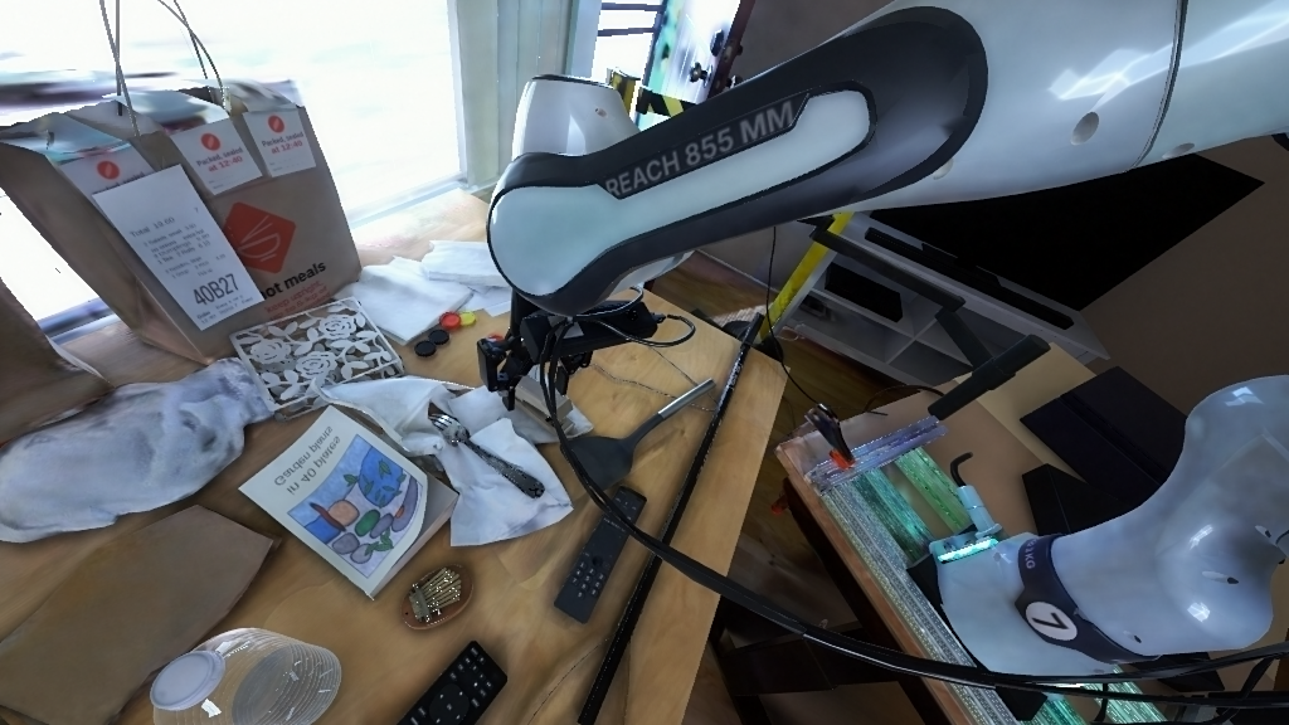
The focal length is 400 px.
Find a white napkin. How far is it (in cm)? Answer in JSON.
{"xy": [490, 504], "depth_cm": 51.8}
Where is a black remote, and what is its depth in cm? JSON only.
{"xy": [471, 679], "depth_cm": 39.1}
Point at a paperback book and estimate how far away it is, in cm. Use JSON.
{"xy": [360, 504], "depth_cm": 45.5}
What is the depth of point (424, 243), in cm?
81.8
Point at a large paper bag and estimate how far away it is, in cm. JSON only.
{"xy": [253, 234], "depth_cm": 52.8}
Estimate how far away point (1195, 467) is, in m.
0.349
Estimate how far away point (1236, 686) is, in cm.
60.5
